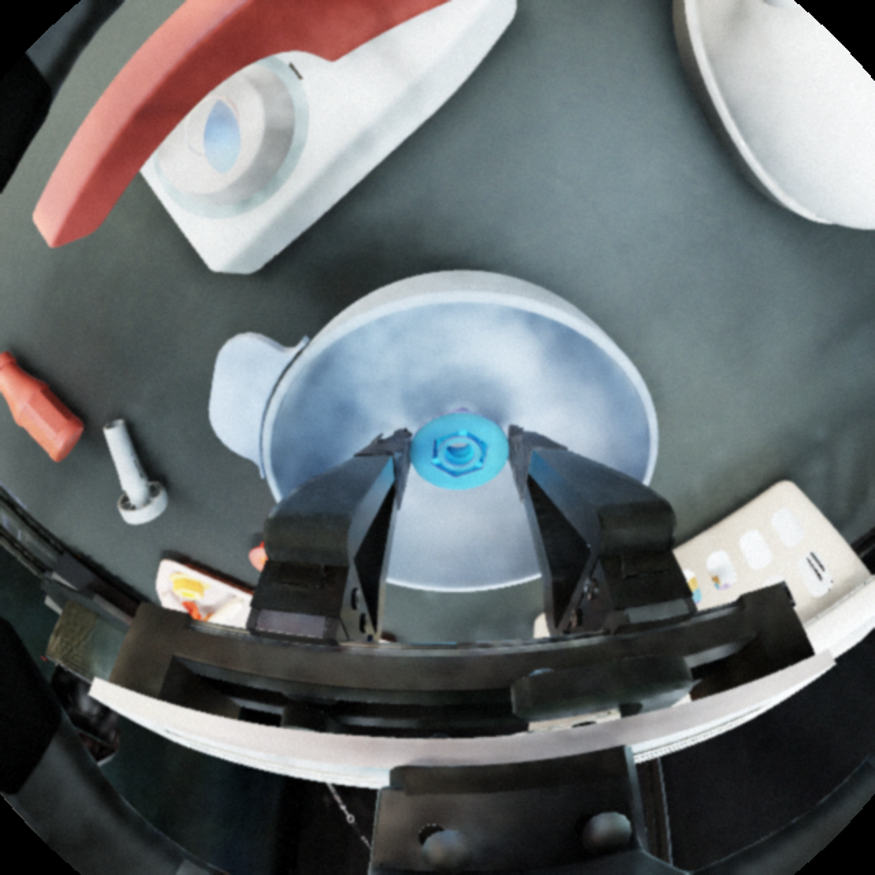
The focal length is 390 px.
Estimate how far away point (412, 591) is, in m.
0.255
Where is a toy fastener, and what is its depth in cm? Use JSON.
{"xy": [142, 498], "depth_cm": 17.5}
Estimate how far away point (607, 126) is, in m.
0.088
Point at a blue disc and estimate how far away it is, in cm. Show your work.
Pixel: (486, 464)
Edges: (413, 465), (505, 434)
Size in the image = sqrt((505 - 413)^2 + (465 - 434)^2) = 97 px
Real size: about 3.6 cm
Distance from the camera = focal length * real size / size in the image = 390 * 3.6 / 97 = 14.5 cm
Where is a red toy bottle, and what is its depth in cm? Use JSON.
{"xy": [55, 434], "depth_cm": 14.2}
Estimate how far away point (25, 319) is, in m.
0.121
